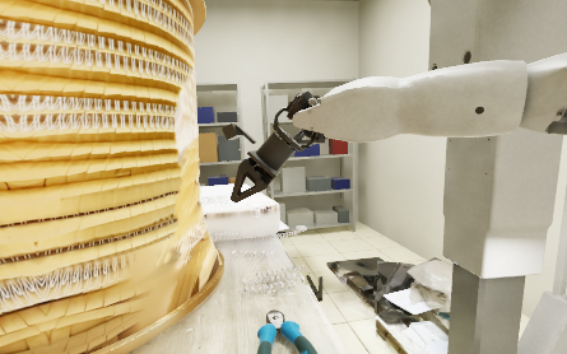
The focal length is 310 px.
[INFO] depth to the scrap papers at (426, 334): 149 cm.
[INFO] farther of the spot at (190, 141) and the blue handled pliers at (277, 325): The spot at (190, 141).
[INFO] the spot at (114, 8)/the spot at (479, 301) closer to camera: The spot at (114, 8).
